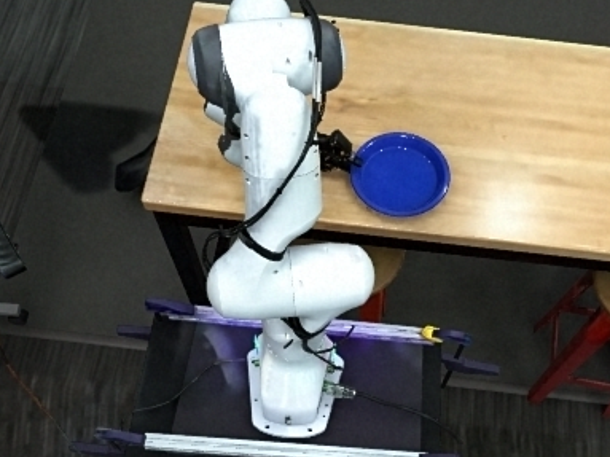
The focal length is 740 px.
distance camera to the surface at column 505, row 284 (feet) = 8.6
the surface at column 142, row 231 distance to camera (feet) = 9.1
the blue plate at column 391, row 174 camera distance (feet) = 5.5
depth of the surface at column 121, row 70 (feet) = 10.3
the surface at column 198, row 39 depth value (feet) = 3.4
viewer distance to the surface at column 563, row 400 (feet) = 7.9
